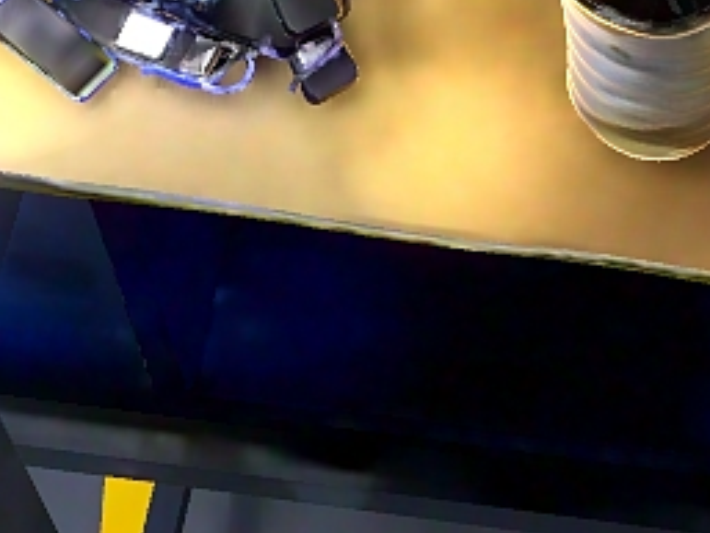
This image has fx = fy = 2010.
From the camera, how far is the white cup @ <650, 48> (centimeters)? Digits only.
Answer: 63.5
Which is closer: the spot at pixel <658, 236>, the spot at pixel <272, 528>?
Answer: spot at pixel <658, 236>
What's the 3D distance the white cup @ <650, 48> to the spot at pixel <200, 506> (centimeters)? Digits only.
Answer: 131.9
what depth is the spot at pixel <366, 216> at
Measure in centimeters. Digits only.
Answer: 69.4
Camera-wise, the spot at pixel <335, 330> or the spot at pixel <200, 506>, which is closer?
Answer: spot at pixel <335, 330>
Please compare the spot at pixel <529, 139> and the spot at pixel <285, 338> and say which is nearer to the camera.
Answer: spot at pixel <529, 139>
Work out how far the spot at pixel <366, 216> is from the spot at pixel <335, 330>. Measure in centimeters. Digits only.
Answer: 38.5
